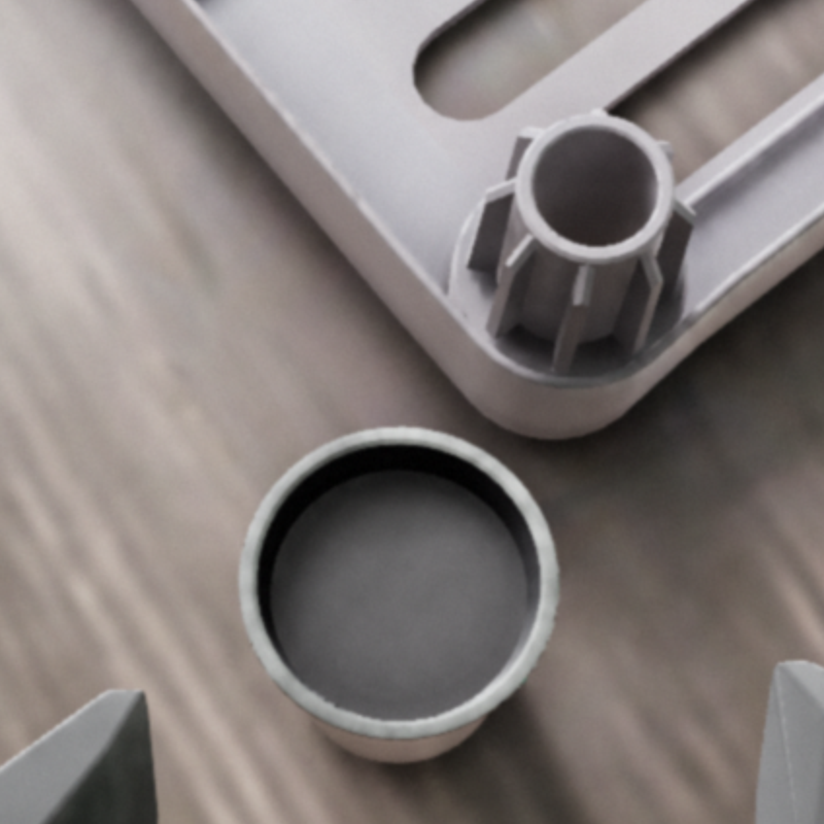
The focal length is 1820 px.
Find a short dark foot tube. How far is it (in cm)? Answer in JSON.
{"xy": [379, 650], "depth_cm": 16.2}
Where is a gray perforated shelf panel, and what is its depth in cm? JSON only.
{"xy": [549, 271], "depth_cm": 16.6}
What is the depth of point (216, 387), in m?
0.202
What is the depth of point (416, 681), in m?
0.161
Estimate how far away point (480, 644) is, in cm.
16.2
